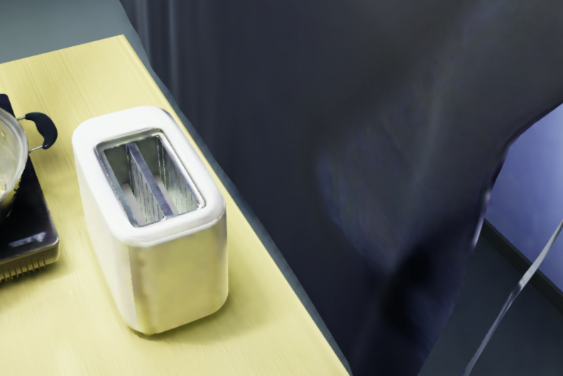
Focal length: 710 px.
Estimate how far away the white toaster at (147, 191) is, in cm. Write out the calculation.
Physical size ≈ 27.1 cm
Opposite edges: (121, 111), (191, 321)
Size in pixels = √((191 − 121)² + (321 − 111)²) = 221 px
Depth = focal length × physical size ÷ size in pixels = 710 × 27.1 ÷ 221 = 87.1 cm
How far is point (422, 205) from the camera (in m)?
1.108
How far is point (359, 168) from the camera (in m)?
1.296
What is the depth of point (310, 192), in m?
1.511
